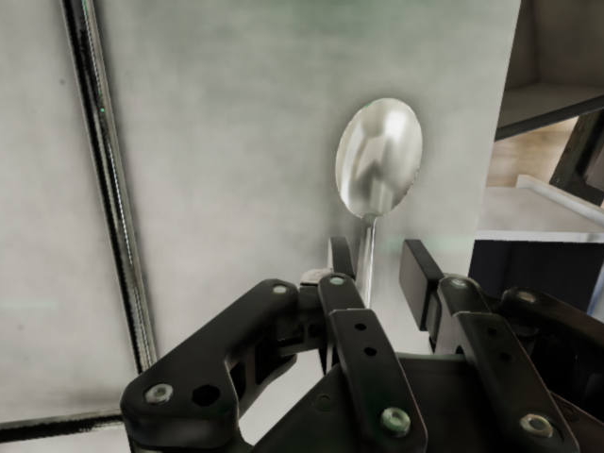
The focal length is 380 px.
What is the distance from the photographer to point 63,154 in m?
0.162

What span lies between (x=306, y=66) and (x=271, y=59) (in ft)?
0.045

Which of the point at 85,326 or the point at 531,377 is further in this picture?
the point at 85,326

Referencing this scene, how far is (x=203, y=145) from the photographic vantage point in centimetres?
15.9

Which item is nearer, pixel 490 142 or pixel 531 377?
pixel 531 377

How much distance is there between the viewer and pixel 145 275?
0.601ft

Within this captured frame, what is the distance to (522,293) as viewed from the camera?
0.384 feet

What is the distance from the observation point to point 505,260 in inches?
26.32

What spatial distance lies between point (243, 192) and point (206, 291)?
0.054m

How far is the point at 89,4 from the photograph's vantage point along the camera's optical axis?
0.441ft

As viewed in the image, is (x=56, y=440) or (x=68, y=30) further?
(x=56, y=440)

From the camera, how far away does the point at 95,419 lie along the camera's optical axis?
0.658 ft

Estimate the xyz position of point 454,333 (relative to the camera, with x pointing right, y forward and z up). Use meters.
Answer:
(0.041, 0.103, -0.029)

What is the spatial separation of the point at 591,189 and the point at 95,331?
71.8 centimetres

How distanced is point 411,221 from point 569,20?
23.1cm

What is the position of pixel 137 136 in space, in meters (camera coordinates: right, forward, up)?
(-0.069, 0.159, 0.038)

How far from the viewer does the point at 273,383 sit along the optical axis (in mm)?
207
